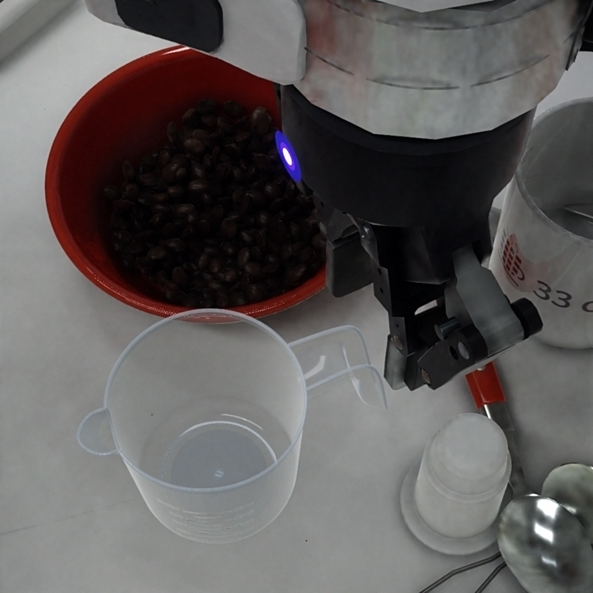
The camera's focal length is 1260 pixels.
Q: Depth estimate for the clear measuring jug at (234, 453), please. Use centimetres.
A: 59.1
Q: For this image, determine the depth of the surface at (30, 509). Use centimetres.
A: 57.9
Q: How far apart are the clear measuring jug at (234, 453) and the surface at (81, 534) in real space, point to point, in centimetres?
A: 7.9
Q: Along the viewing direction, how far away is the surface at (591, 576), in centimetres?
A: 54.0
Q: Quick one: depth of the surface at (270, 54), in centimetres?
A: 31.6
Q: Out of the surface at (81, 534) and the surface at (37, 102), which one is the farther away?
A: surface at (37, 102)
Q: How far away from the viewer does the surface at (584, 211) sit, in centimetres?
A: 60.9
